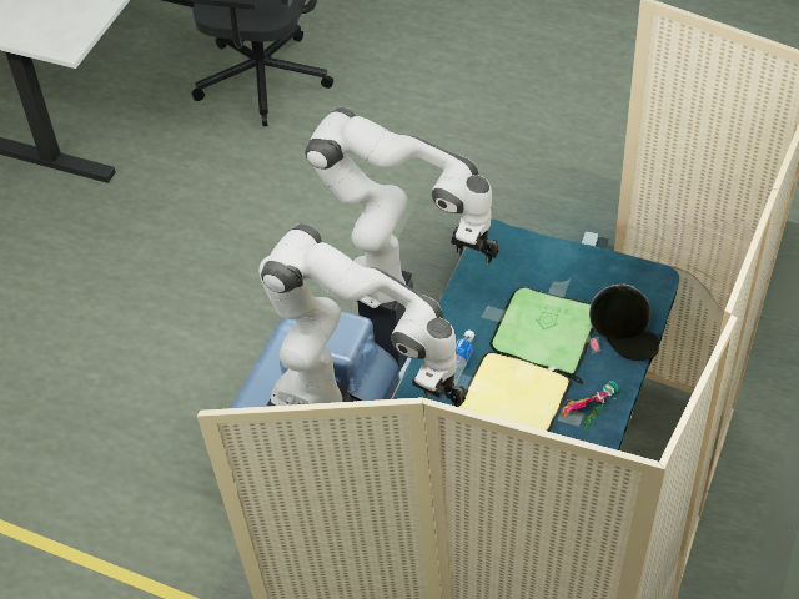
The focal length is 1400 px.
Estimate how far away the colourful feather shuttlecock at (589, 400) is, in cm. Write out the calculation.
True size: about 19.1 cm
Edge pixels: (564, 413), (617, 386)
Size in the image = sqrt((617 - 564)^2 + (413 - 386)^2) = 59 px
Depth = focal length * true size / size in the image = 1400 * 19.1 / 59 = 453.2 cm
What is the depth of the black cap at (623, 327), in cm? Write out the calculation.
True size: about 24.7 cm
Edge pixels: (612, 285), (632, 360)
Size in the image = sqrt((632 - 612)^2 + (360 - 285)^2) = 78 px
Depth = focal length * true size / size in the image = 1400 * 24.7 / 78 = 443.3 cm
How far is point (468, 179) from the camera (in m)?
4.103
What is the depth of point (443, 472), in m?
3.357
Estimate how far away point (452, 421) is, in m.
3.177
